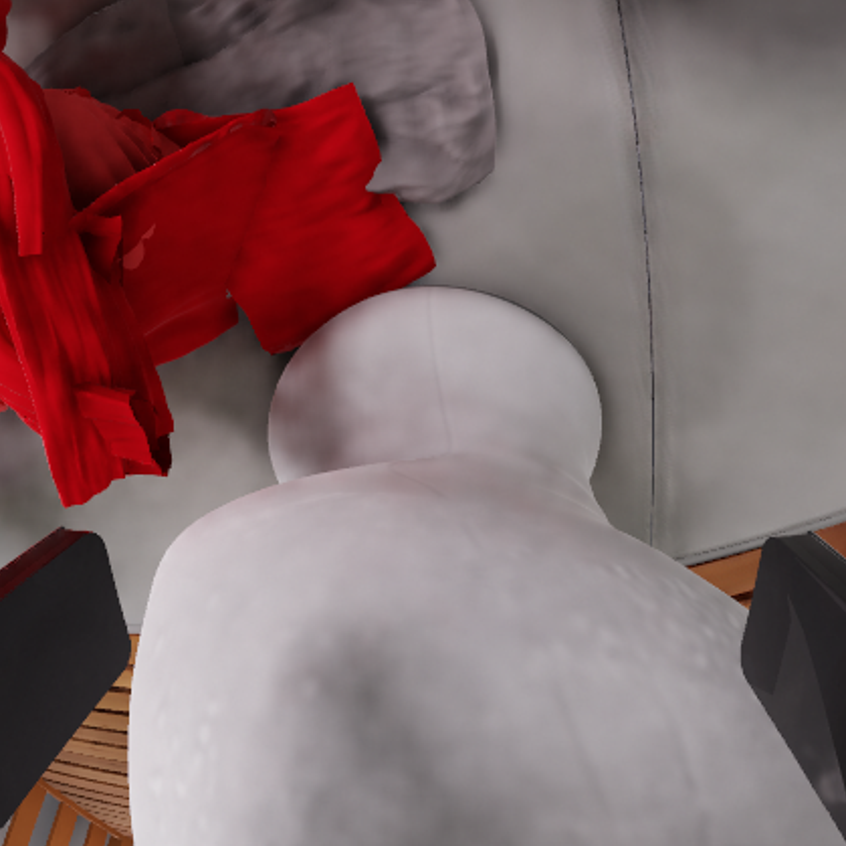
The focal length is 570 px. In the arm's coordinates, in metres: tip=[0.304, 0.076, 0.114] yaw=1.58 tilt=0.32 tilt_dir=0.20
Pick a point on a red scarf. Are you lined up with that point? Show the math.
Red scarf: pixel (61, 340)
Where the gripper would land: (430, 247)
Gap right in the image: about -0.096 m
Gap up in the image: about 0.013 m (measured parallel to the ground, though from here the point appears below the landing spot)
Image right, in the arm's axes = (cos(yaw), sin(yaw)) = (cos(1.58), sin(1.58)) = (-0.009, 1.000)
Image up, in the arm's axes = (-sin(yaw), cos(yaw)) = (-1.000, -0.009)
Move = gap right * image right + gap up * image up = -0.096 * (-0.009, 1.000) + 0.013 * (-1.000, -0.009) = (-0.012, -0.096) m
Goal = tip + move = (0.304, 0.076) + (-0.012, -0.096) = (0.292, -0.020) m
Length of the move = sqrt((-0.012)^2 + (-0.096)^2) = 0.097 m
Lined up (within 0.02 m)? 0.097 >= 0.02, so no
